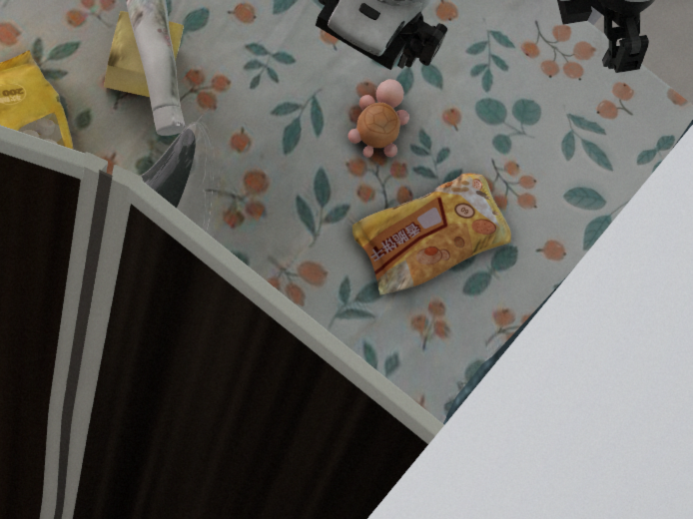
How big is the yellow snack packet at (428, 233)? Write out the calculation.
Real size ~ 15.3 cm
Opposite edges: (370, 260), (496, 203)
Size in the image = sqrt((496 - 370)**2 + (260 - 203)**2) = 138 px
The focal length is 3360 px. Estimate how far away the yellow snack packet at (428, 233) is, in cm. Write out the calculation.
Depth = focal length * real size / size in the image = 3360 * 15.3 / 138 = 372.5 cm
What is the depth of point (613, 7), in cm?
331.8
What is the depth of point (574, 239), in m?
3.686
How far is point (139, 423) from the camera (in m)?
3.146
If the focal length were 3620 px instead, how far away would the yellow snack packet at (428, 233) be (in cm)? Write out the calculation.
Depth = focal length * real size / size in the image = 3620 * 15.3 / 138 = 401.3 cm
